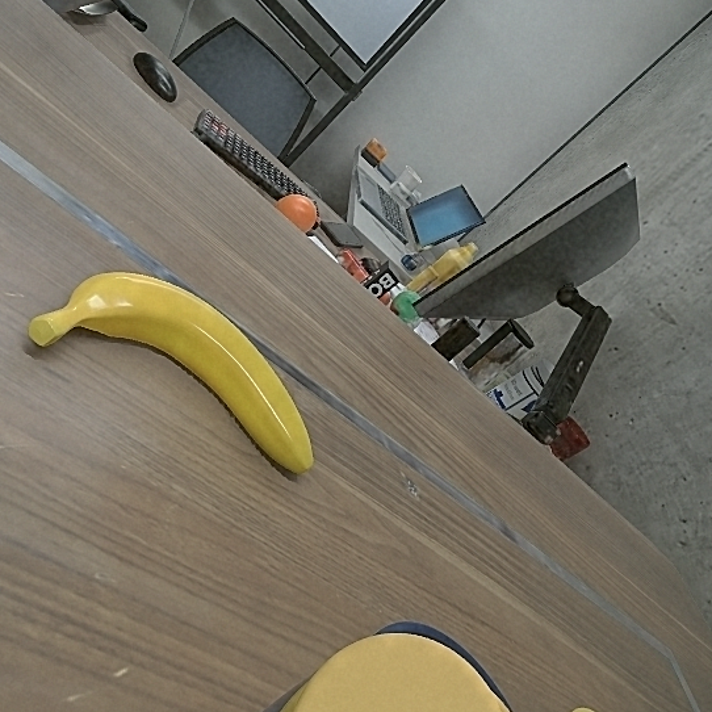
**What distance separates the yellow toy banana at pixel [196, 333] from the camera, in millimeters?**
Approximately 342 millimeters

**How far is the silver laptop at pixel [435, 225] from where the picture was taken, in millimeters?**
Approximately 1799 millimeters

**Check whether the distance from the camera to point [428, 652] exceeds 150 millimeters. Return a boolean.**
False

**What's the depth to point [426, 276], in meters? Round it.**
Approximately 1.43 meters

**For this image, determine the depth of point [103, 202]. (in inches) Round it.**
Approximately 16 inches

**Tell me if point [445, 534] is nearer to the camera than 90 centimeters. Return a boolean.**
True

